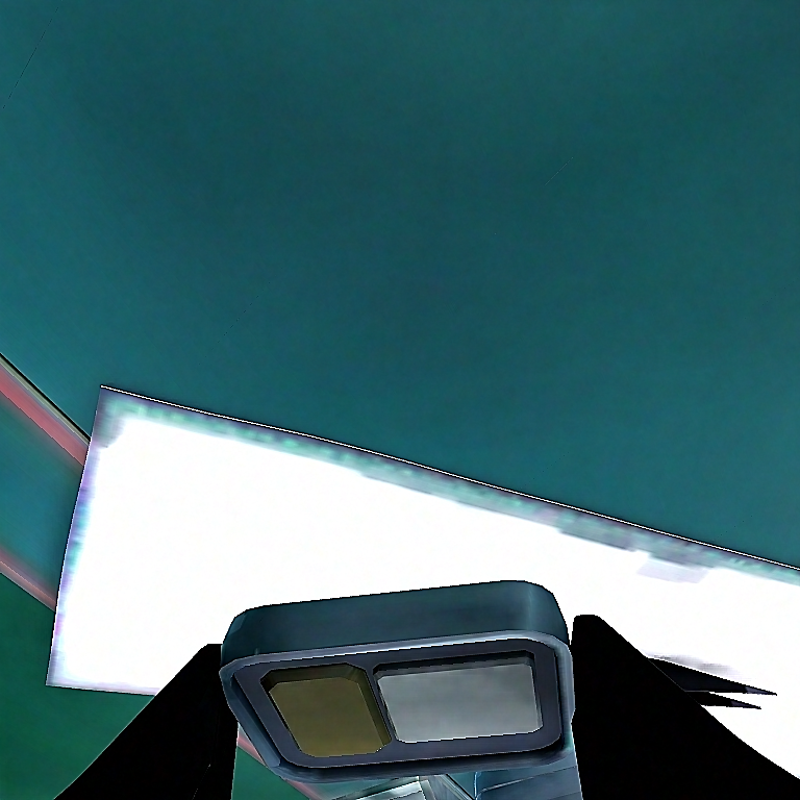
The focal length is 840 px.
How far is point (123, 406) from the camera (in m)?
0.155
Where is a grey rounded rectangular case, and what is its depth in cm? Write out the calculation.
Position in the image: (495, 647)
Opposite edges: (227, 702), (572, 668)
Span in pixels = √((572 - 227)² + (702 - 668)²) = 347 px
Real span ≈ 4.4 cm
Depth = focal length × real span / span in pixels = 840 × 4.4 / 347 = 10.7 cm
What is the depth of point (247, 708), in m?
0.109
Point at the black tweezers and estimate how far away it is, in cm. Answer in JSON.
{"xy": [701, 688], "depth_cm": 21.1}
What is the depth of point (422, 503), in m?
0.175
